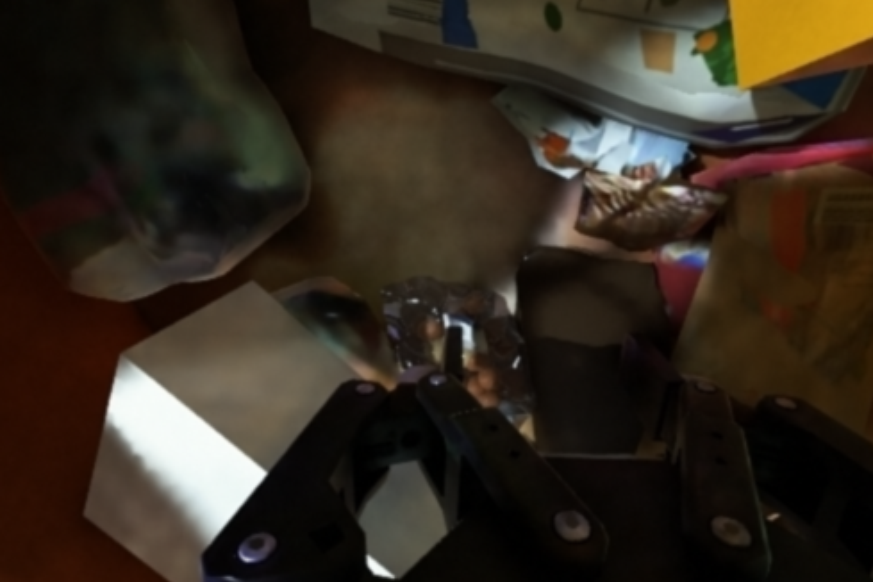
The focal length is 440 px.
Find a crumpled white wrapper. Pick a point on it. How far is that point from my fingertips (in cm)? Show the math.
Where the fingertips would meet: at (540, 349), depth ~ 17.1 cm
Crumpled white wrapper: at (598, 147), depth ~ 14.2 cm
Ahead = object depth - fingertip depth = 14.2 - 17.1 = -2.9 cm
Right of the fingertips ~ 1.4 cm
Down from the fingertips ~ -6.8 cm
Straight-line distance = sqrt(ahead**2 + right**2 + down**2) = sqrt((-2.9)**2 + 1.4**2 + (-6.8)**2) = 7.5 cm
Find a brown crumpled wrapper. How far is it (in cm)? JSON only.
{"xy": [654, 206], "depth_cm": 14.6}
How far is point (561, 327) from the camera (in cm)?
17.6
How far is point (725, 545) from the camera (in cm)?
6.8
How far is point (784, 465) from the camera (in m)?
0.116
